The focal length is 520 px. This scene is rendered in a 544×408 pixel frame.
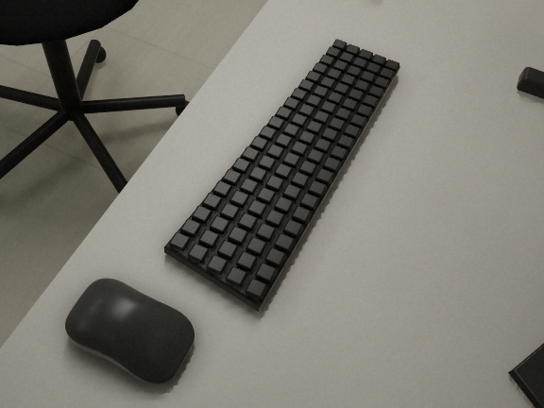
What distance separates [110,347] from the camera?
0.385 m

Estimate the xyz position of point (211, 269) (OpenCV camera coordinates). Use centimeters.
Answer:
(-5.2, 5.6, 44.0)

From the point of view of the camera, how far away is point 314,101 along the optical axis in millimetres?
565

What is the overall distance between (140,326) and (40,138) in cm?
105.2

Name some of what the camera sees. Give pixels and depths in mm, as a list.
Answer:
- mouse [129, 343]: 386 mm
- keyboard [265, 182]: 503 mm

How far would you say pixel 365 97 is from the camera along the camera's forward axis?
57.7cm

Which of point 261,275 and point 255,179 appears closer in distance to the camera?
point 261,275

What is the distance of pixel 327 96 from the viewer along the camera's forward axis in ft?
1.897

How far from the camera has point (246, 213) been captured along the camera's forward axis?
18.68 inches

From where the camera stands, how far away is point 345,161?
0.537m

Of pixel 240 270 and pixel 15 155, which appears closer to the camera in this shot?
pixel 240 270

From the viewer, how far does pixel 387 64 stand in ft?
2.007

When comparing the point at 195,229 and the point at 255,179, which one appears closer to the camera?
the point at 195,229

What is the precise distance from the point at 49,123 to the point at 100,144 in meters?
0.147

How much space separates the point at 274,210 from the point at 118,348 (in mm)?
183

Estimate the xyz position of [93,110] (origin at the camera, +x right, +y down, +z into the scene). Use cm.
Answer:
(-47.1, -24.9, 135.8)

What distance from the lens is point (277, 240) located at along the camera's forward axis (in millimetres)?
463

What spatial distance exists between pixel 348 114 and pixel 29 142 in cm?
99.3
